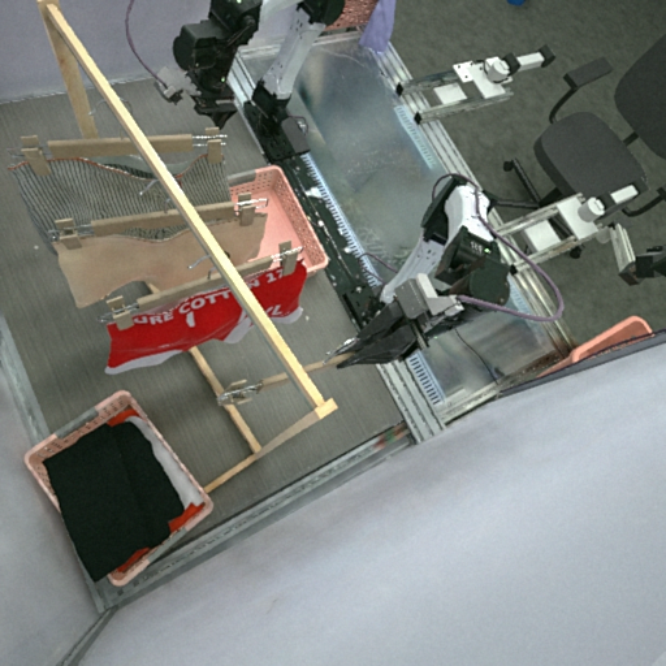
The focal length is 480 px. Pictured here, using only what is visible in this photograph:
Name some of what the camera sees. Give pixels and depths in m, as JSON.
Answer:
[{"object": "pink basket", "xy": [142, 562], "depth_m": 0.862}, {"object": "black cloth", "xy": [128, 501], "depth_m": 0.887}, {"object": "white cloth", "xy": [167, 462], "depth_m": 0.942}, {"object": "wooden clothes rack", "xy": [60, 29], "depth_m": 0.581}, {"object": "empty wooden hanger", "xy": [234, 390], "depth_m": 0.565}]

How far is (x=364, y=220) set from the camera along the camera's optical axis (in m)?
1.333

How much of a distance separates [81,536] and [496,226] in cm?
131.2

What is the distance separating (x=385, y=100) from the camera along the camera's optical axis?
150.1cm

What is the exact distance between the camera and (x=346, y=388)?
3.808ft

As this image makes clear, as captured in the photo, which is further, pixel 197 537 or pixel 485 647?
pixel 197 537

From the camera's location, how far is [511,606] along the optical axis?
0.248 meters

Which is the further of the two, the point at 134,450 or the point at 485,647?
the point at 134,450

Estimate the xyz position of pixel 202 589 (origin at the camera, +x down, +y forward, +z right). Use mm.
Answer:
(384, 717, -195)

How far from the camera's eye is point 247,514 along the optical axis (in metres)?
1.023

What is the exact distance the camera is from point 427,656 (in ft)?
0.794

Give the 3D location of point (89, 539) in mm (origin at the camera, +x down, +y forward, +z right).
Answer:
(361, 839, -427)

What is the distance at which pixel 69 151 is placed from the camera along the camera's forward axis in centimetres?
66.2

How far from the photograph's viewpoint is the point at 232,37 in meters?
0.878

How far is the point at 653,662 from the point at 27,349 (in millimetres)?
1123

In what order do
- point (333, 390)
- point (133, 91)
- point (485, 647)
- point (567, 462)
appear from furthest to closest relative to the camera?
point (133, 91), point (333, 390), point (567, 462), point (485, 647)

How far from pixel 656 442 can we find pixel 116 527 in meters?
0.852

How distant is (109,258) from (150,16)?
2.772ft
